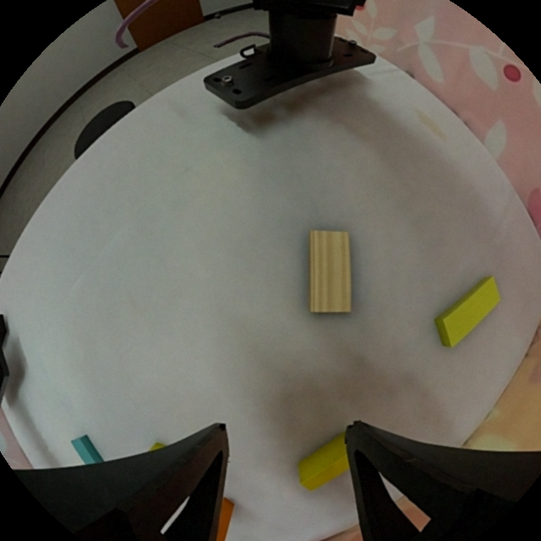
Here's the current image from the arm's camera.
From where the picture was taken, the long yellow block seen at [483, 295] is about 15 centimeters away.
The teal block seen at [90, 452] sits 14 centimeters from the camera.
The segment joining the teal block seen at [90, 452] and the striped wooden block seen at [323, 243] has a length of 34 centimeters.
The straight-line distance between the long yellow block seen at [483, 295] and the point at [173, 218] is 30 centimeters.
Of the pair the striped wooden block seen at [323, 243] and the point at [192, 84], the one farther out is the point at [192, 84].
Straight-line distance, the point at [115, 320] to the point at [247, 495]: 21 centimeters.
Looking through the camera, the point at [270, 67] is about 16 centimeters away.
